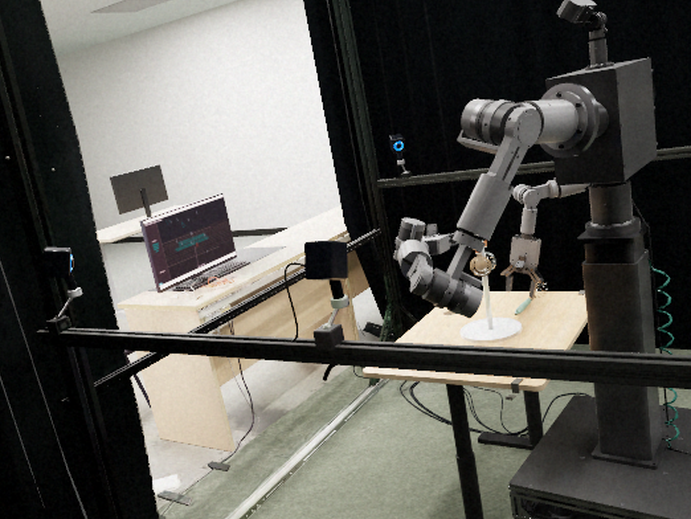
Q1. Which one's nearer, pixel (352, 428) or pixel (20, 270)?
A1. pixel (20, 270)

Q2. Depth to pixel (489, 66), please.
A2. 3.34 m

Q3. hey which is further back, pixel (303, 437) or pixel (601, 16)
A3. pixel (303, 437)

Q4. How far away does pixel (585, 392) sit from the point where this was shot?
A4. 3.20 m

